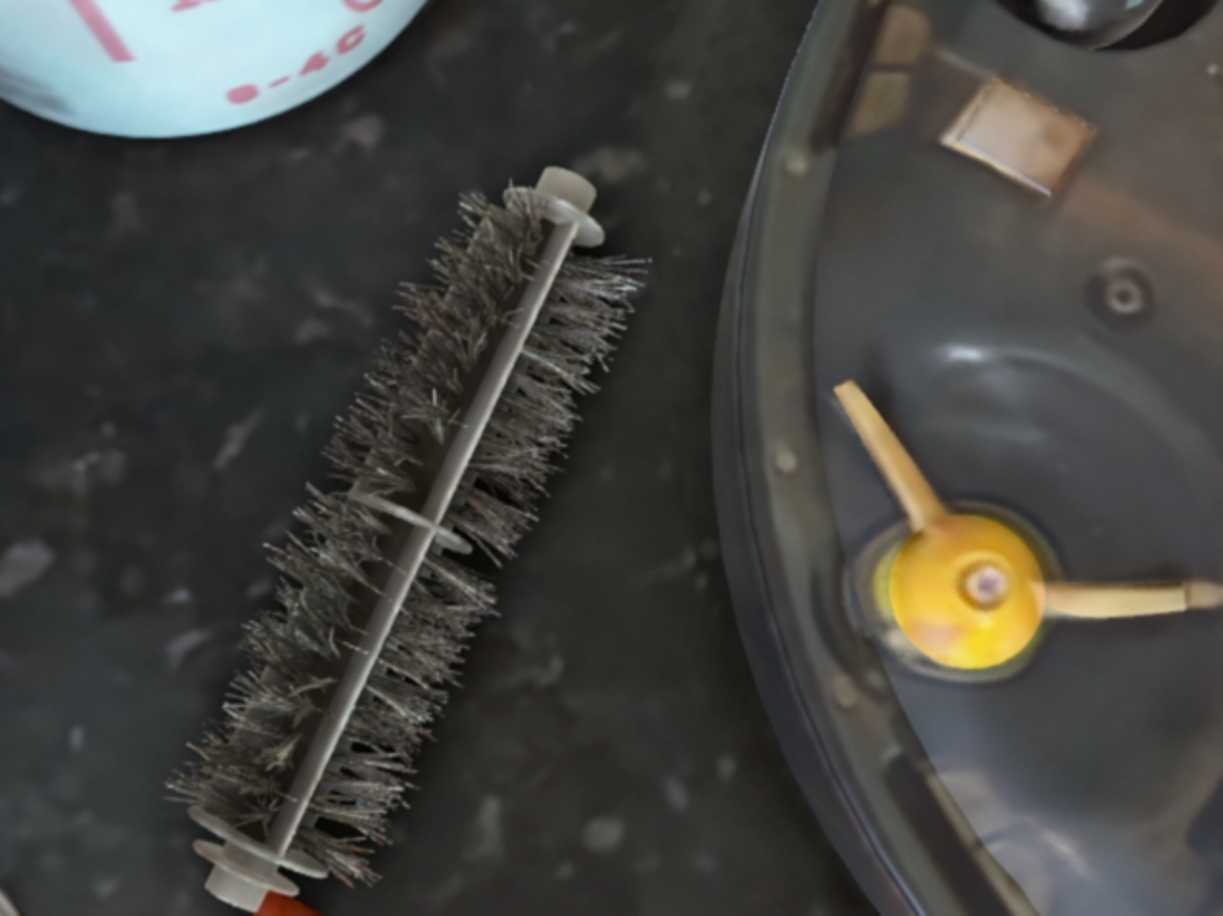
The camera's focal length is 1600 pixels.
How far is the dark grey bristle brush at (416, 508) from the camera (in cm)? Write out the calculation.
Actual size ~ 17.2 cm
Opposite edges: (233, 904), (572, 172)
Size in the image = sqrt((572 - 233)**2 + (904 - 172)**2) = 807 px
Depth = focal length * actual size / size in the image = 1600 * 17.2 / 807 = 34.1 cm
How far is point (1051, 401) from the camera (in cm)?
28.4
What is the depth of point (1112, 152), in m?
0.289
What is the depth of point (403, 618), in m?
0.352
